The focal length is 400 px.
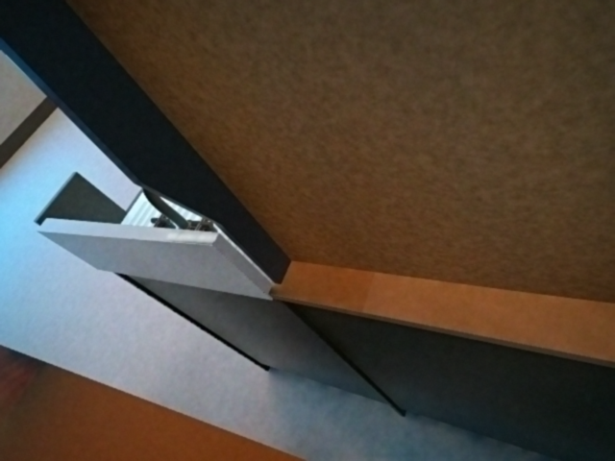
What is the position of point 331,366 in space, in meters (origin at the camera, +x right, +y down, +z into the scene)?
(0.040, 0.228, 0.673)

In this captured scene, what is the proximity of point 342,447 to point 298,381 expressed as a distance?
0.178m

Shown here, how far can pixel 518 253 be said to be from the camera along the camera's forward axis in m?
0.274

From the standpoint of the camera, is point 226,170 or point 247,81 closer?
point 247,81

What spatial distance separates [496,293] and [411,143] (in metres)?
0.168

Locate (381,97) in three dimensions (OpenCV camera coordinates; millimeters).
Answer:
(38, -68, 205)

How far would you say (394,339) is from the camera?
42.1cm

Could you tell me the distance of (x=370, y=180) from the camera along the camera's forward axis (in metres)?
0.266

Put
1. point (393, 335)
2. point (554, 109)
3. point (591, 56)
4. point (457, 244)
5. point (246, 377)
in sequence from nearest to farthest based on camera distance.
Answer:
point (591, 56), point (554, 109), point (457, 244), point (393, 335), point (246, 377)

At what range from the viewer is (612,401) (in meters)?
0.343

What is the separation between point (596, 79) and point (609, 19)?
25 mm

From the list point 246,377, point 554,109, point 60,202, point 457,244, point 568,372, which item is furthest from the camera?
point 246,377

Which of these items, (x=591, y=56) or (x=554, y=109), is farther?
(x=554, y=109)

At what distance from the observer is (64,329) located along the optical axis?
4.773 feet

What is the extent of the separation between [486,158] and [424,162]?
0.111 ft

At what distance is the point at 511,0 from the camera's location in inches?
5.76

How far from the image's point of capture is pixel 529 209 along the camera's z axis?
9.23 inches

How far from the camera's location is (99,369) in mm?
1259

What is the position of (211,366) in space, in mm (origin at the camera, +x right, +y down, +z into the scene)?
(-257, 365, 1078)

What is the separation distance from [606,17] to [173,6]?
0.189 metres

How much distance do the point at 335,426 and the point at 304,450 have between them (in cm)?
8.4

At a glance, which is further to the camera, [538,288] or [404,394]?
[404,394]

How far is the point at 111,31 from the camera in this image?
0.780 ft
